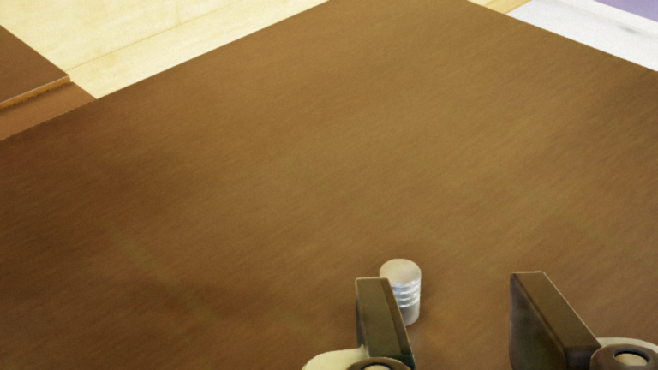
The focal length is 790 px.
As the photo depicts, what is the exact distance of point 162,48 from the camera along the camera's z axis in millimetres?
1251

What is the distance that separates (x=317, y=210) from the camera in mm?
263

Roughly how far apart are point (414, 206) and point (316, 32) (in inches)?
5.22

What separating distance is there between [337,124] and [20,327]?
136 millimetres

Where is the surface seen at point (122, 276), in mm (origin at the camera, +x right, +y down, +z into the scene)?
(-63, 28, 241)

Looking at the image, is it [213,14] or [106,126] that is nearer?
[106,126]

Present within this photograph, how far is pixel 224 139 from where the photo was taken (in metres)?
0.298

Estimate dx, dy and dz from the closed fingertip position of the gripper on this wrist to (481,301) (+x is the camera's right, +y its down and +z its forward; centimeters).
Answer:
(1.8, 0.4, 5.9)

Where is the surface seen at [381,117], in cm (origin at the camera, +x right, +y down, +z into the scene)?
(2.0, -2.6, 30.6)

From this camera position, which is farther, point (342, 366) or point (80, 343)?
point (80, 343)

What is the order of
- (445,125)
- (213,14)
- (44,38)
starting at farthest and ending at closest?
(213,14), (44,38), (445,125)

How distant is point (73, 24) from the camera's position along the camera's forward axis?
44.34 inches

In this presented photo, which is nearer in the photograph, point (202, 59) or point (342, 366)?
point (342, 366)

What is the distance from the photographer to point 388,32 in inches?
14.27

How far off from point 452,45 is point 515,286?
205 millimetres

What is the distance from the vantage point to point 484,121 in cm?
30.2

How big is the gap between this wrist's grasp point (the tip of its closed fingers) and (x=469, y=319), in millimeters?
56

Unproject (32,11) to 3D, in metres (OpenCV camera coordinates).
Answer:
(-0.402, -0.235, 1.076)

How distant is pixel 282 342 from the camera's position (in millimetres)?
218

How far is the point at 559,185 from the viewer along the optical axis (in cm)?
26.9

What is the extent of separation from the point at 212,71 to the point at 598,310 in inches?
7.47

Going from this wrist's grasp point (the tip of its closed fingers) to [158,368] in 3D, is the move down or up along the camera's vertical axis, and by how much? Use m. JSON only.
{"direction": "down", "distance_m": 0.020}

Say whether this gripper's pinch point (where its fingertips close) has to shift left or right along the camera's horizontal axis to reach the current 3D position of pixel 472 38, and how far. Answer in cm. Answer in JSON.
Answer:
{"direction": "right", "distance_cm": 3.8}

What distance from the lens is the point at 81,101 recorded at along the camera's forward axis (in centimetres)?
81.8

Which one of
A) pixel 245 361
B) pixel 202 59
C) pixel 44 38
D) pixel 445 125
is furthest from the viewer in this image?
pixel 44 38

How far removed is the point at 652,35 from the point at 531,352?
1787 millimetres
